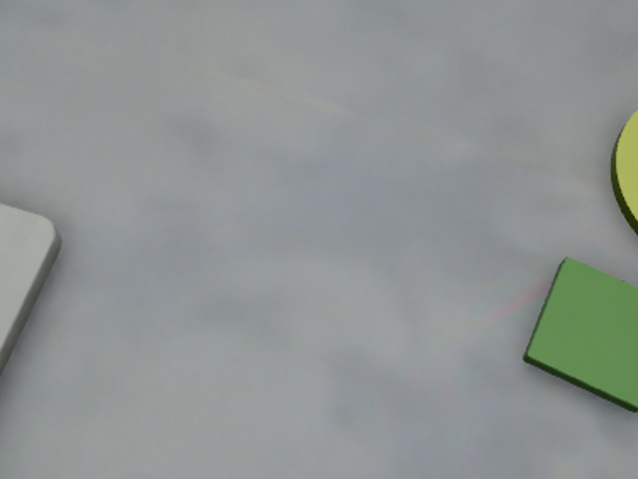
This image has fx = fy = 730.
The distance from the camera to the spot at column 469, row 70 comes out to 18.8cm.
Comparing the spot at column 209, row 311 with the spot at column 350, row 24, the nearer to the camera is the spot at column 209, row 311.
Measured from the camera, the spot at column 338, row 85 is 18.5cm away.
Between the spot at column 72, row 433 and the spot at column 258, row 36, the object deeper in the scene is the spot at column 258, row 36.
Straight-line distance, the spot at column 469, row 70 to the spot at column 72, row 433: 12.9cm.
The spot at column 503, row 272 lies at roughly 16.6cm from the camera.
